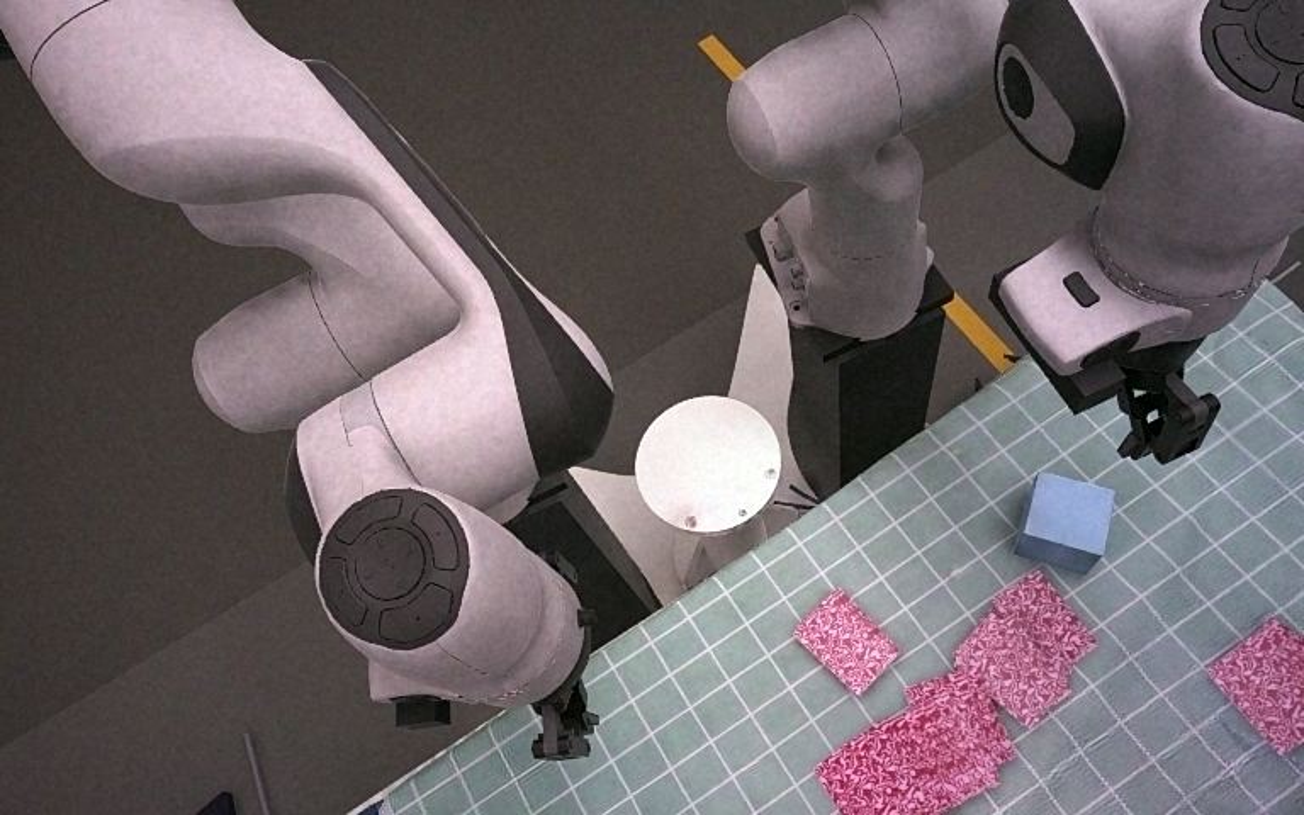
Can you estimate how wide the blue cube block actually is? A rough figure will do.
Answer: ~8 cm.
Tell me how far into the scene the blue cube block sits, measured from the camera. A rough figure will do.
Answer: ~85 cm.
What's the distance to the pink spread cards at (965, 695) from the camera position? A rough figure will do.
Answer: ~86 cm.
